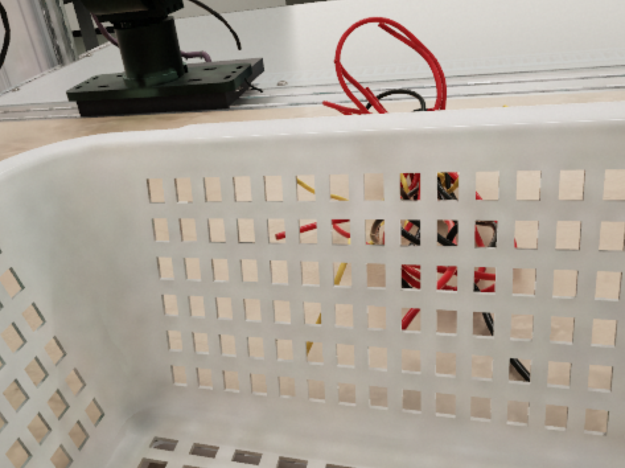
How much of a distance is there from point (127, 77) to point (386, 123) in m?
0.49

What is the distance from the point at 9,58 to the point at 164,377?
0.78m

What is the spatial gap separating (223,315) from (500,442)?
13.8 cm

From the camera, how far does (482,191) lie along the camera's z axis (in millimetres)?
368

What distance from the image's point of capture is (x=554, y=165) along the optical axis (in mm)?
165

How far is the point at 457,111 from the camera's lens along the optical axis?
0.586 feet

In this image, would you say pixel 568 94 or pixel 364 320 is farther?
pixel 568 94

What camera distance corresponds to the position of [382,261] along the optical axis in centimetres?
18.4

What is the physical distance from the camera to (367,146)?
0.574 ft

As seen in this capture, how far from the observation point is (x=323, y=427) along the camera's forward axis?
203 mm

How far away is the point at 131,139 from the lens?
19.4cm

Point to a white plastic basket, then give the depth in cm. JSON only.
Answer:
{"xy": [83, 270], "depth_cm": 20.0}

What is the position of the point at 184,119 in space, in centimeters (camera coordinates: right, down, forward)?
(-12.6, -11.2, 56.6)

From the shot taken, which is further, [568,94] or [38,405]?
[568,94]

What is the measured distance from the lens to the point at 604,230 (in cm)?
31.6

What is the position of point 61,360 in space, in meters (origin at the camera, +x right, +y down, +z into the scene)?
(-0.085, 0.043, 0.191)

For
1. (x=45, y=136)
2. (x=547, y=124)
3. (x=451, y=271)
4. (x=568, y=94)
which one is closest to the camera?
(x=547, y=124)
